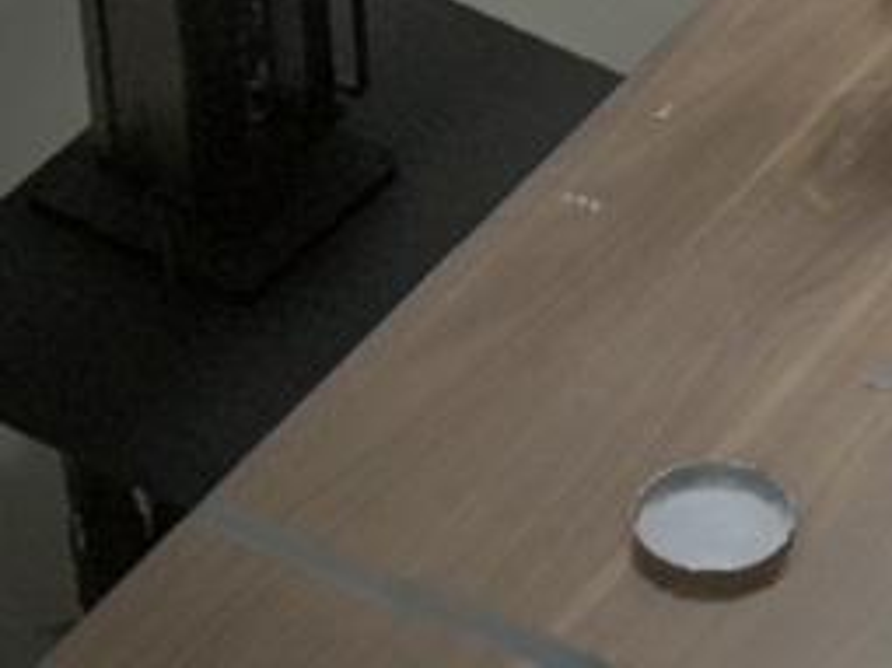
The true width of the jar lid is nine centimetres.
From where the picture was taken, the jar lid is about four hundred twenty-two centimetres away.
